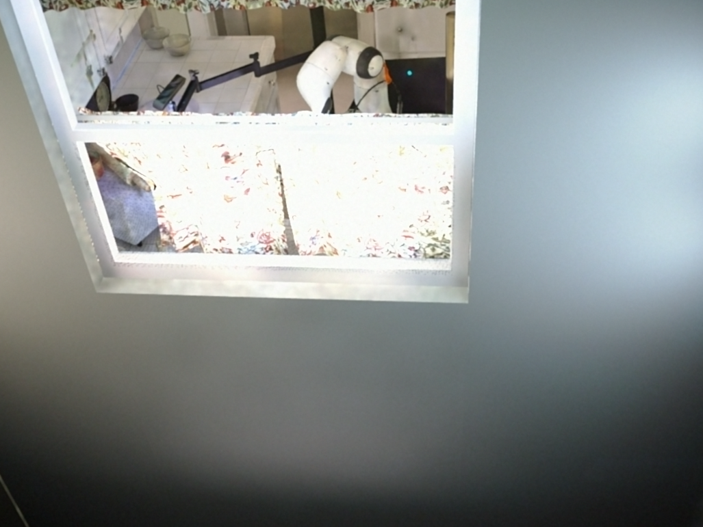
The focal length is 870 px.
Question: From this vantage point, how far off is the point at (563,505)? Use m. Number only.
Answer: 2.71

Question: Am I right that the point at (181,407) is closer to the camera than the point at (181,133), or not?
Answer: no

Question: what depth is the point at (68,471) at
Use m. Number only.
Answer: 2.86

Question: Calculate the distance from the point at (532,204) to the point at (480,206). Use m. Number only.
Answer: 0.11

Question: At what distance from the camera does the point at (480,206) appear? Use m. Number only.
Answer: 1.94

